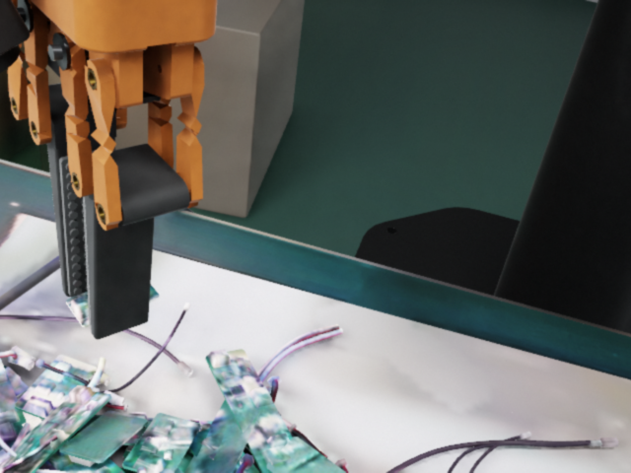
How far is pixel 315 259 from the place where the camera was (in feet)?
1.320

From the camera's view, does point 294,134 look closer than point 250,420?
No

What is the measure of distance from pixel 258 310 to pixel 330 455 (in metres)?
0.088

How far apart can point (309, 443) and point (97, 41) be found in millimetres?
172

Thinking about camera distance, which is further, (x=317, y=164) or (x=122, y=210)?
(x=317, y=164)

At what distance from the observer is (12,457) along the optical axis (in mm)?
263

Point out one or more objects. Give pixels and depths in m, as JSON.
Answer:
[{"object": "circuit board", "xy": [53, 429], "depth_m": 0.269}, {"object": "short board", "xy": [113, 425], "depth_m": 0.284}]

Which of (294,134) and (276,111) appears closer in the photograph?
(276,111)

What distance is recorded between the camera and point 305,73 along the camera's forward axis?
7.307 feet

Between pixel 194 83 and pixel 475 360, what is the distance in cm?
20.4

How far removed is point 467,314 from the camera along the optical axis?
1.254 feet

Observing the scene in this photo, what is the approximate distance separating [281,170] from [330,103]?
1.313 ft

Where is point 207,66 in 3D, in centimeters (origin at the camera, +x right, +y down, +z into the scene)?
(-20.1, -31.7, 141.2)

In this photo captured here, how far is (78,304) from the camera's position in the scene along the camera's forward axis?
0.948ft

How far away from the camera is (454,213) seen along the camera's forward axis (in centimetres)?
98.6

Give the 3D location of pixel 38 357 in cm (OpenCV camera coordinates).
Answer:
(-11.7, 5.1, 32.2)

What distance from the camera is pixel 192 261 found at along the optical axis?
0.386 m

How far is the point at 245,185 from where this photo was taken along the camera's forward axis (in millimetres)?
1548
